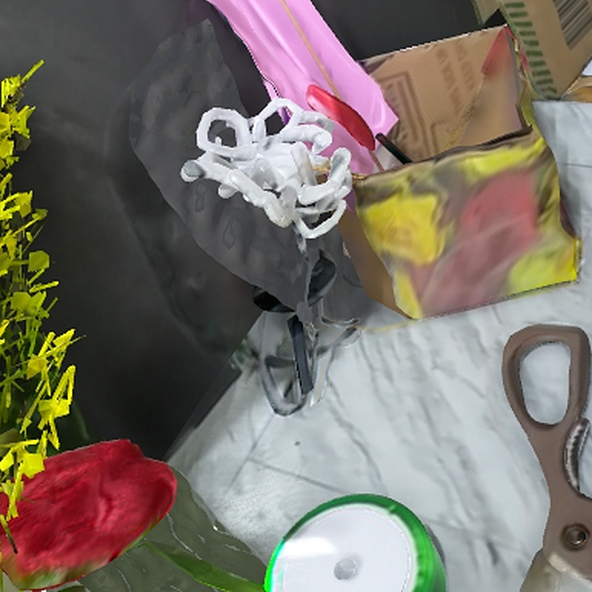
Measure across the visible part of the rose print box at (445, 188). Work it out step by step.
Real size ≈ 14.9 cm
Edges: (411, 47), (474, 305)
Size in the image = √((474 − 411)² + (305 − 47)²) = 266 px
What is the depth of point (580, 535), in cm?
41.4
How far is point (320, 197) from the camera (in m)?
0.43
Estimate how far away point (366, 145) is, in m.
0.49
